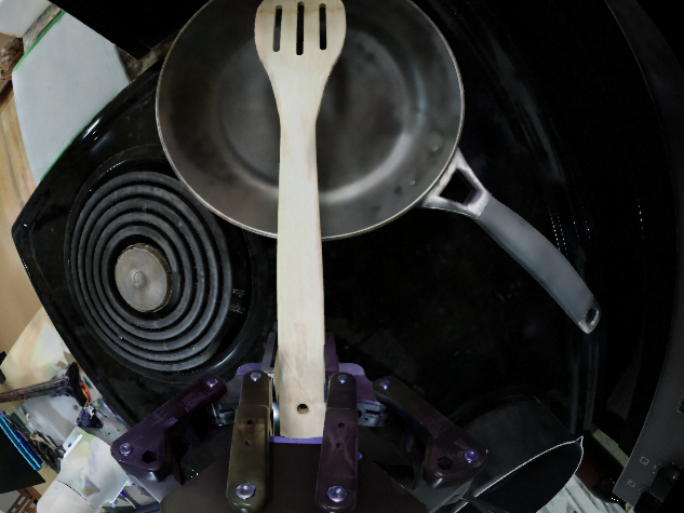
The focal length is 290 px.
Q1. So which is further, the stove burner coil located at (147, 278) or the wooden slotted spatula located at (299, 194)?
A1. The stove burner coil lies farther out.

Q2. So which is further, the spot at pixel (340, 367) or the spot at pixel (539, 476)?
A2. The spot at pixel (539, 476) lies farther out.

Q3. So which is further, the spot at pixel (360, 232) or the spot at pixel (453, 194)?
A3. The spot at pixel (453, 194) lies farther out.

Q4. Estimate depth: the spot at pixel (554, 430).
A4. Roughly 20.9 centimeters from the viewpoint.

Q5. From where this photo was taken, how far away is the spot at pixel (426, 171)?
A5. The camera is 19.0 centimeters from the spot at pixel (426, 171).

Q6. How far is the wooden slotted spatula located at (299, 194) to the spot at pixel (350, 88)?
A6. I'd say 11.2 centimeters.

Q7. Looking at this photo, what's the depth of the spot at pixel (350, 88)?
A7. Roughly 19.6 centimeters.

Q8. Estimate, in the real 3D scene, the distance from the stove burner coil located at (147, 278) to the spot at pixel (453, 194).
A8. It comes to 27.7 centimeters.

